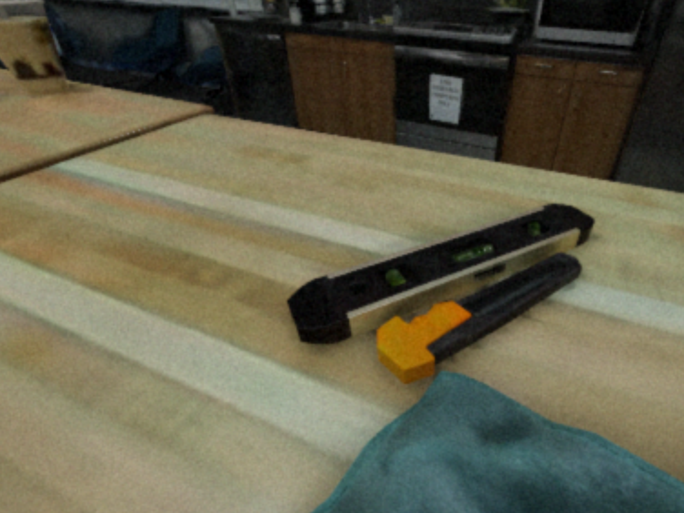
Farther one, the iced coffee cup seen at (30, 31) or the point at (179, 384)? Answer: the iced coffee cup seen at (30, 31)
Farther one, the point at (235, 201) or the point at (544, 288)? Answer: the point at (235, 201)
Farther one, the point at (197, 166) or the spirit level seen at (322, 301)? Answer: the point at (197, 166)
Farther one, the point at (139, 330) or the point at (370, 144)? Answer: the point at (370, 144)
What's the length of the vector from the iced coffee cup seen at (30, 31) to the spirit level seen at (322, 301)? Answer: about 71.1cm
How far away does the point at (181, 452) sit from the point where this was shot? Answer: about 18.3cm
Work out how far the point at (370, 144) is from the point at (181, 452). Answer: about 35.0cm
Distance, the point at (197, 166) to the point at (235, 201)? Answer: about 9.8cm
